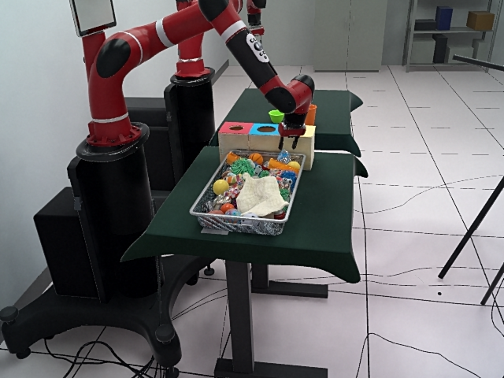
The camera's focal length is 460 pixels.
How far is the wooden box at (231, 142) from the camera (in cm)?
196.3
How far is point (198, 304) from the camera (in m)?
2.27
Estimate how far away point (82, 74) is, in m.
2.70
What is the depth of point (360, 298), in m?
2.27
